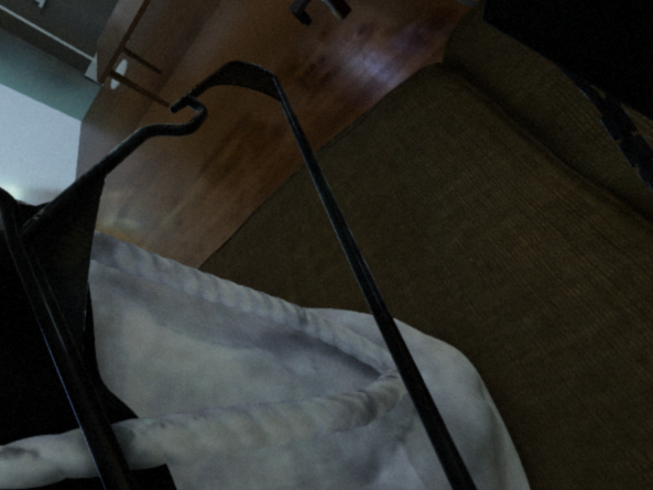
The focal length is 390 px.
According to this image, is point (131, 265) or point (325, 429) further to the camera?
point (131, 265)

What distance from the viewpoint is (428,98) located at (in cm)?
50.5

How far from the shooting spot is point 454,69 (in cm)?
51.3

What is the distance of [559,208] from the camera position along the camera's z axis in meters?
0.400

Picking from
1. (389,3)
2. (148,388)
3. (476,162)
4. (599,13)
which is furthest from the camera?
(389,3)

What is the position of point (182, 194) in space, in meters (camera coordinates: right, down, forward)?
(-0.730, -0.251, 1.794)

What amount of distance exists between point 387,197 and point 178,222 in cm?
147.5

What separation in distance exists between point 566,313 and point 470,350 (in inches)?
3.19

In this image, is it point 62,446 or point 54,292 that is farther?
point 54,292

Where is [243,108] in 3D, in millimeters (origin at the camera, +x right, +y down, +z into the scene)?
(-385, -608, 1655)

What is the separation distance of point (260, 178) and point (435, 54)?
0.691 m

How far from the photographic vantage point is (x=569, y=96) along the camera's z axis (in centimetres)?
42.4

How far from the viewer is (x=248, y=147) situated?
1.554 metres

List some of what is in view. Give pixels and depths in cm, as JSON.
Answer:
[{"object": "black clothes hanger", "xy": [56, 268], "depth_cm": 11.0}]

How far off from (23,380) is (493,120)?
482 millimetres

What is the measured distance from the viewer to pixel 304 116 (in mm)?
1390

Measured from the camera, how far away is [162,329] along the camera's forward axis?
19.6 centimetres

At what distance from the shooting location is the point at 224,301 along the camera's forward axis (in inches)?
8.51
